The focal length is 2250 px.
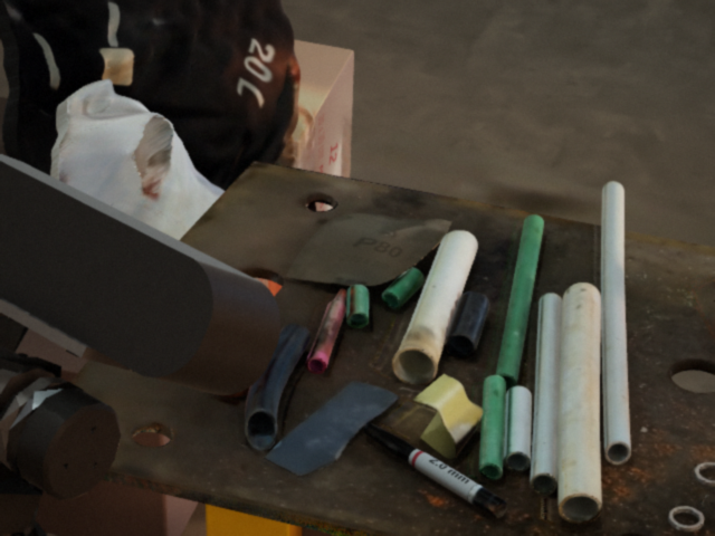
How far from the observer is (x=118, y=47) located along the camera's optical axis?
2.98m

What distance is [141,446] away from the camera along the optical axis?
179.3 cm

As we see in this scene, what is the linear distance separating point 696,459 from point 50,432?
1.11 meters

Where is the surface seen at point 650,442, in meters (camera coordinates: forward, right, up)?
(1.819, 0.237, -0.141)

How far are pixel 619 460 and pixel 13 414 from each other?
1.07 metres

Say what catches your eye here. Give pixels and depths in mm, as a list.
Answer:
- light grey pipe (542, 441): 1780 mm
- long green pipe (511, 353): 1888 mm
- grey sandpaper strip (296, 450): 1793 mm
- short green pipe (496, 437): 1787 mm
- wide white pipe (428, 337): 1878 mm
- thick cream pipe (575, 327): 1900 mm

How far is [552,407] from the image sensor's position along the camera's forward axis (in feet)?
5.97

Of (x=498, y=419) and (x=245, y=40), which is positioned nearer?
(x=498, y=419)

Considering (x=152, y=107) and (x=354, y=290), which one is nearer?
(x=354, y=290)

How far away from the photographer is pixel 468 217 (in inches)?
83.27

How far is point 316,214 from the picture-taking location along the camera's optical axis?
83.05 inches

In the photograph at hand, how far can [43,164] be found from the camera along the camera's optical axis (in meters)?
2.97

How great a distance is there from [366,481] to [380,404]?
0.10 meters

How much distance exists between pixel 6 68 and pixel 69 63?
6.42 inches

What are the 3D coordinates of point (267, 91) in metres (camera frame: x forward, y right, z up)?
(2.954, -0.118, 0.232)

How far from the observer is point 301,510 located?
5.674 ft

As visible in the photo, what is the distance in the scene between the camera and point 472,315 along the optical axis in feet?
6.30

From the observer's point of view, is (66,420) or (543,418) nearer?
(66,420)
